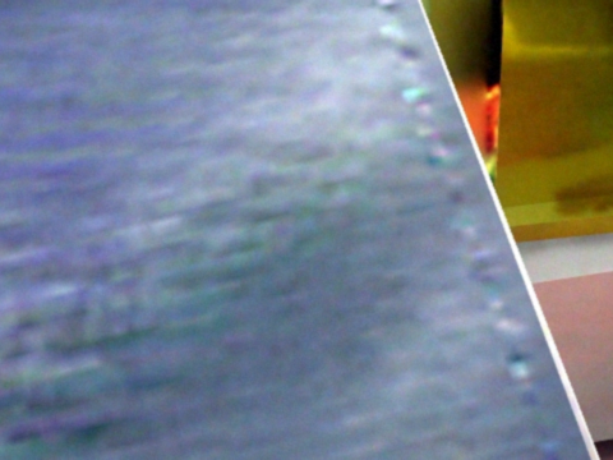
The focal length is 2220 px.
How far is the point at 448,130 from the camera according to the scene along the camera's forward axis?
1.702ft

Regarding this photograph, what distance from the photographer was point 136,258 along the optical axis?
502 millimetres

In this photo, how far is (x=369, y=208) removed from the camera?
506 mm

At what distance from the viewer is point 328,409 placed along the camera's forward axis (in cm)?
47.3

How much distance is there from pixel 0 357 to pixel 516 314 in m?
0.114

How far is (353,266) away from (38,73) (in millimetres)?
99

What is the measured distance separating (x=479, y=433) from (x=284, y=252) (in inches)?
2.57

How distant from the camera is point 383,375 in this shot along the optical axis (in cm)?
47.7

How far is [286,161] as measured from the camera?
0.516 metres

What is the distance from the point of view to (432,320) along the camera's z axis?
0.485 meters

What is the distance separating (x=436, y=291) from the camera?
1.608 feet

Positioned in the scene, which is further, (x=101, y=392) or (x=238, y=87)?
(x=238, y=87)

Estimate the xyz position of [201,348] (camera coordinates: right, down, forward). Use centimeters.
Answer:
(-2.3, 2.6, 48.5)

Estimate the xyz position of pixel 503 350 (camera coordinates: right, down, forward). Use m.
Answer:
(0.043, 0.026, 0.479)

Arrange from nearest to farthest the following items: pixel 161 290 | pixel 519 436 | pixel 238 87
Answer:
1. pixel 519 436
2. pixel 161 290
3. pixel 238 87

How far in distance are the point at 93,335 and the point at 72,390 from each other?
0.59 inches

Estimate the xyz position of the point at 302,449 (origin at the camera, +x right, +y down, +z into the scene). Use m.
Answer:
(-0.001, 0.046, 0.467)

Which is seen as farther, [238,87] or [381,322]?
[238,87]

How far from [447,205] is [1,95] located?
0.114 metres

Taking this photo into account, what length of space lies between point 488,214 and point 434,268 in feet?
0.064

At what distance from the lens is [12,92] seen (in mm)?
536

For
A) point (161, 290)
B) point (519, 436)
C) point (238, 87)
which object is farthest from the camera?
point (238, 87)

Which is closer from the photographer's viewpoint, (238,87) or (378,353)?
(378,353)
